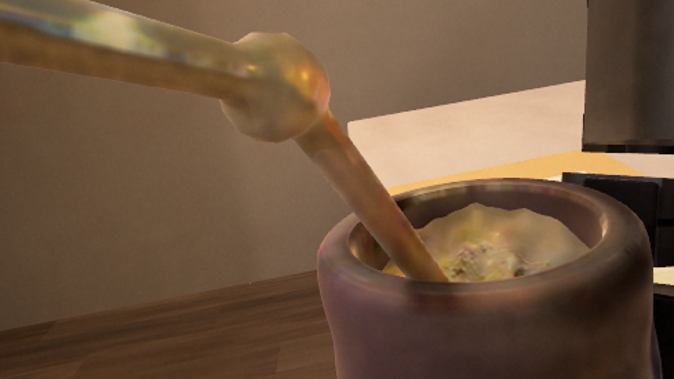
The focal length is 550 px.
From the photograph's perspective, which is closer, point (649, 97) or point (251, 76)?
point (649, 97)

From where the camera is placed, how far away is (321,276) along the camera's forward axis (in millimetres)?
111

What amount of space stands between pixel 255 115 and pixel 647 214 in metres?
0.109

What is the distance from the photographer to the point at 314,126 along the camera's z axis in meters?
0.073

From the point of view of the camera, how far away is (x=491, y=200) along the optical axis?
0.142 m

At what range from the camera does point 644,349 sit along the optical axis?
0.098m

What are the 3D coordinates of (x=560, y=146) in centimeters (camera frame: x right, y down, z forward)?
(24.7, -4.7, 58.4)

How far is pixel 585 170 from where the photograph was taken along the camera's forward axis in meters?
0.490

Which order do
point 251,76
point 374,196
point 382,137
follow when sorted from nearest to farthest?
point 251,76 → point 374,196 → point 382,137

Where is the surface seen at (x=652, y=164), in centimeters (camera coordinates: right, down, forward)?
(29.1, -2.2, 47.9)

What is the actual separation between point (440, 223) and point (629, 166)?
0.423 metres

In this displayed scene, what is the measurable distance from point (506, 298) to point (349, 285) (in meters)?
0.029

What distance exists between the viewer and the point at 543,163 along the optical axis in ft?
1.742

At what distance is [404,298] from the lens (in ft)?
0.303

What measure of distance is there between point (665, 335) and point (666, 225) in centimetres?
2.8

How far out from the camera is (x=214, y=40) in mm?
60

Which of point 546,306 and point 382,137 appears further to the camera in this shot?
point 382,137
